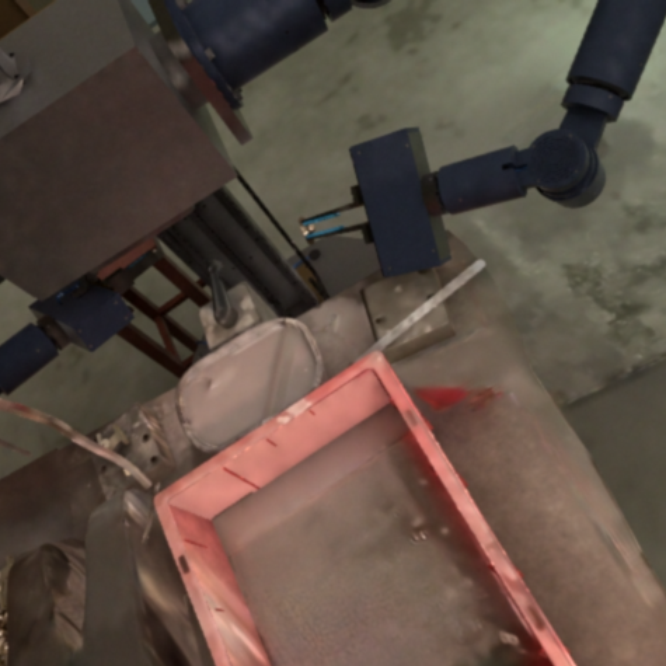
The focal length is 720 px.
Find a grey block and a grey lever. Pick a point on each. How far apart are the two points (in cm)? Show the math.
Grey block: pixel (403, 295), depth ≈ 90.6 cm
Grey lever: pixel (220, 316), depth ≈ 98.7 cm
Offset across the image ≈ 24.2 cm
Depth offset = 98.7 - 90.6 = 8.1 cm
Total distance = √(offset across the image² + depth offset²) = √(24.2² + 8.1²) = 25.5 cm
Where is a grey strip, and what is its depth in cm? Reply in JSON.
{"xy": [453, 286], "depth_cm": 88.0}
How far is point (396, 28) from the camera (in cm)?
246.4
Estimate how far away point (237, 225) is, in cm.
130.0
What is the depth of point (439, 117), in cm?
221.3
